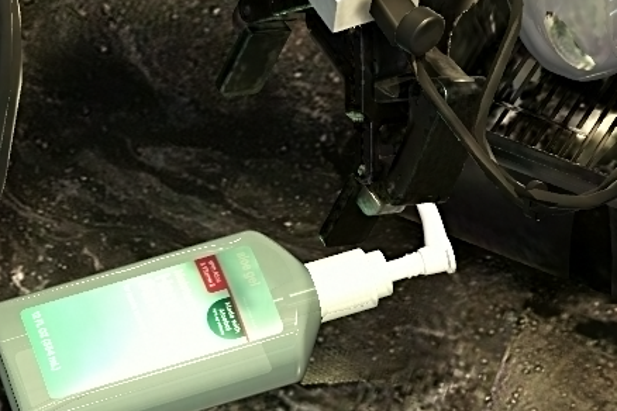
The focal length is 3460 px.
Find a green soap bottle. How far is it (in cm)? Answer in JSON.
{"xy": [182, 311], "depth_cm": 152.3}
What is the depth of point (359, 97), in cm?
140.2
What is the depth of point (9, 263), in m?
1.603
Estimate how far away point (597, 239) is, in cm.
153.7
